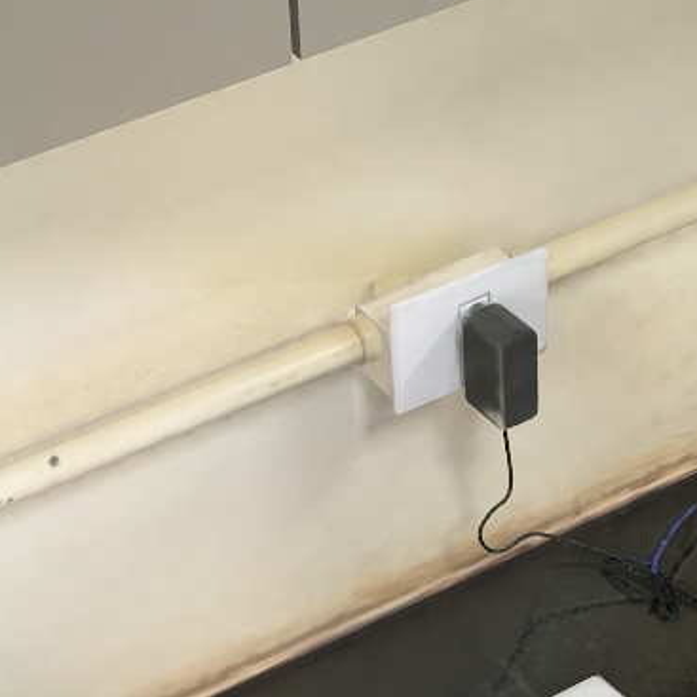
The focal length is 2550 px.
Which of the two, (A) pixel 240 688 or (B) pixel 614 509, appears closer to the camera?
(A) pixel 240 688

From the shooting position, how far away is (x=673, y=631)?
1.672 meters

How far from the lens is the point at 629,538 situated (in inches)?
68.78

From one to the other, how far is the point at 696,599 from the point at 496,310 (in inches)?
11.61

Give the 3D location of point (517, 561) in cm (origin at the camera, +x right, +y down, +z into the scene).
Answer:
(11.5, 14.4, 173.3)

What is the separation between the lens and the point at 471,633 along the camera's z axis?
5.504ft

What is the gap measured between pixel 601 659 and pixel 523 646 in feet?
0.169

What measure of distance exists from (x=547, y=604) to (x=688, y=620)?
93 millimetres

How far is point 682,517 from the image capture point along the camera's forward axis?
1.730m

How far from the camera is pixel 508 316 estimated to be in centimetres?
150.7

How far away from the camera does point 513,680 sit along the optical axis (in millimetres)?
1641

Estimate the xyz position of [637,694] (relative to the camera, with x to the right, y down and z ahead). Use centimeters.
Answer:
(18.4, 22.0, 162.7)

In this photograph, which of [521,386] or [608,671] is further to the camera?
[608,671]

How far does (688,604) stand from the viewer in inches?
66.60

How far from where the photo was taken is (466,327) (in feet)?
4.956

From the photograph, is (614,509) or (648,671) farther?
(614,509)
